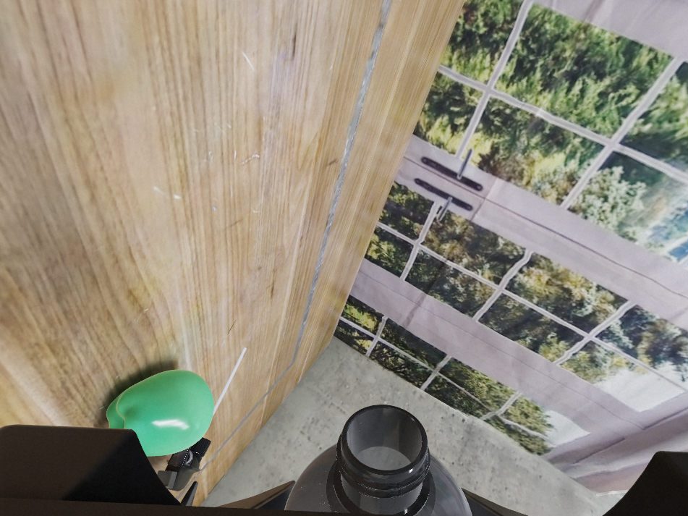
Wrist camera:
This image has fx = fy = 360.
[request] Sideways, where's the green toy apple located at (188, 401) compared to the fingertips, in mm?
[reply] Left: 153 mm
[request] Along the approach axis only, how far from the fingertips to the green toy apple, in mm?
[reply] 132 mm
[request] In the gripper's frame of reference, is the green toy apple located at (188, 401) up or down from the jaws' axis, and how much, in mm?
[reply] Down: 64 mm
